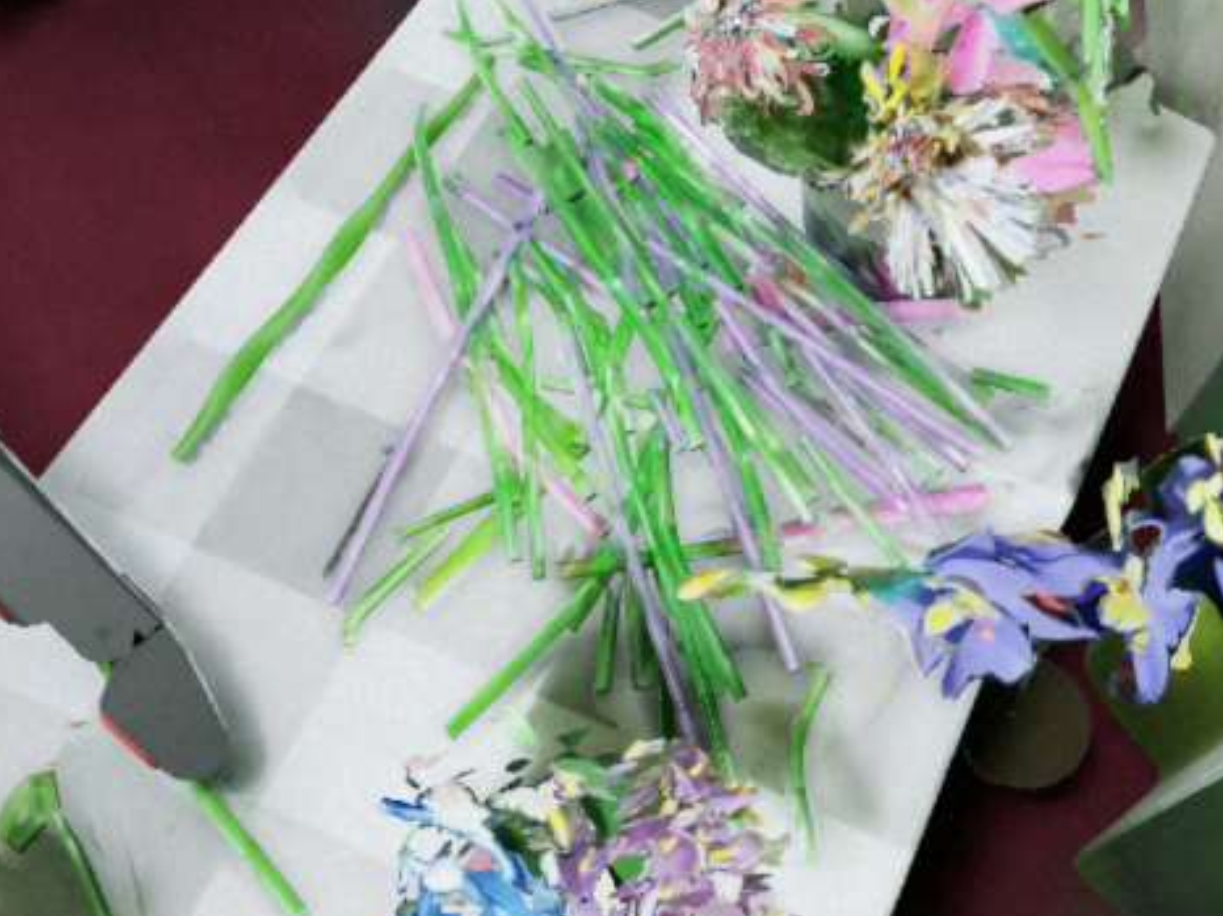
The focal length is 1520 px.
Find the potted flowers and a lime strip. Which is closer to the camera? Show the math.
Potted flowers: pixel (912, 169), depth ~ 53.1 cm
Lime strip: pixel (468, 557), depth ~ 62.9 cm
Depths: 53.1 < 62.9
Closer to the camera: potted flowers
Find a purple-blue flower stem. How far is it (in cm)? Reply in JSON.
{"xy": [1003, 623], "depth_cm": 57.9}
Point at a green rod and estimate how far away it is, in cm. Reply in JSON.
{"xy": [665, 140], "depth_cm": 71.1}
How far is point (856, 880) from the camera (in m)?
0.588
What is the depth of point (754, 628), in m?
0.628
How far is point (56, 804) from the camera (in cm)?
58.4
